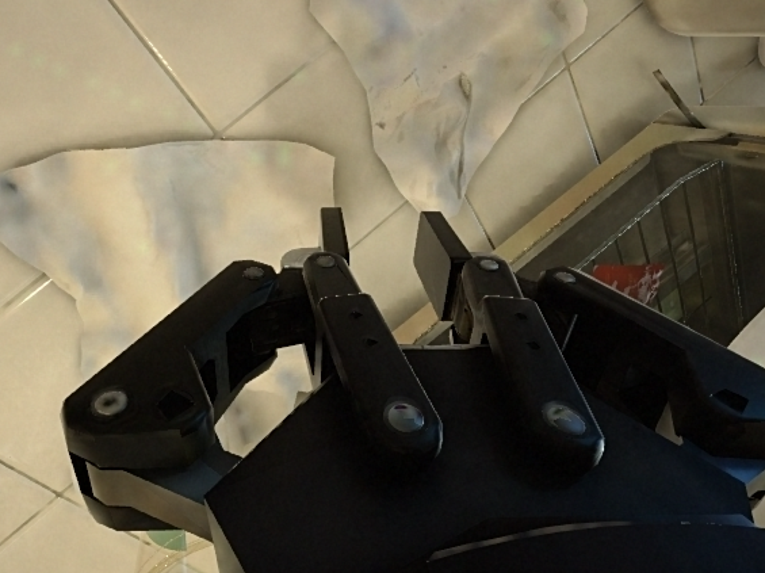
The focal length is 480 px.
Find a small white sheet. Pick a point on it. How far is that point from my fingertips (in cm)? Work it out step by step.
Where the fingertips would meet: at (378, 233), depth ~ 17.2 cm
Small white sheet: at (423, 29), depth ~ 28.0 cm
Forward = object depth - fingertip depth = 28.0 - 17.2 = 10.8 cm
Right of the fingertips ~ 3.7 cm
Down from the fingertips ~ -12.5 cm
Total distance = sqrt(forward**2 + right**2 + down**2) = sqrt(10.8**2 + 3.7**2 + (-12.5)**2) = 16.9 cm
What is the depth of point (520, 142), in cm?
34.5
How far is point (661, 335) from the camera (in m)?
0.104
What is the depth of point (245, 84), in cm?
26.5
